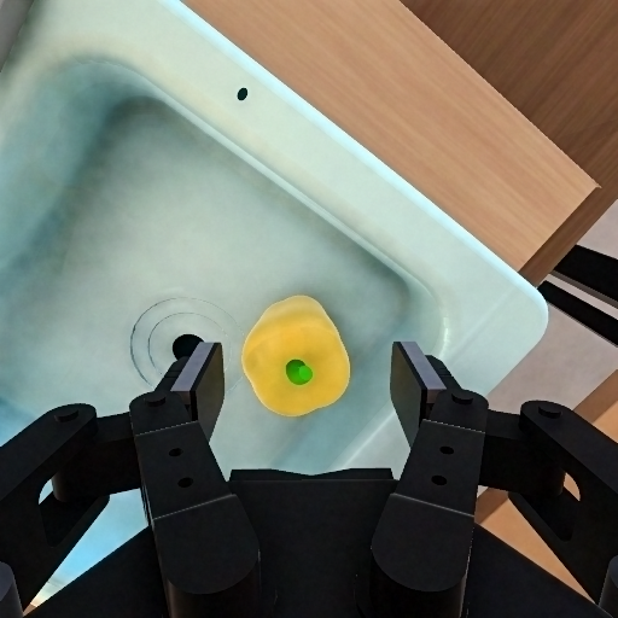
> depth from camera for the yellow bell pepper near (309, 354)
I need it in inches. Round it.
About 7 inches
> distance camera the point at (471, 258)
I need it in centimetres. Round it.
About 16 centimetres
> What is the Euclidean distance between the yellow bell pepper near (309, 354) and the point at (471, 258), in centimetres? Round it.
About 7 centimetres
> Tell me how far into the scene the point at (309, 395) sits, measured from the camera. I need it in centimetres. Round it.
About 18 centimetres
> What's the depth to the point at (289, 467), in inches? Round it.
About 9 inches
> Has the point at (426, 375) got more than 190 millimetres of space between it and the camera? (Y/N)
N
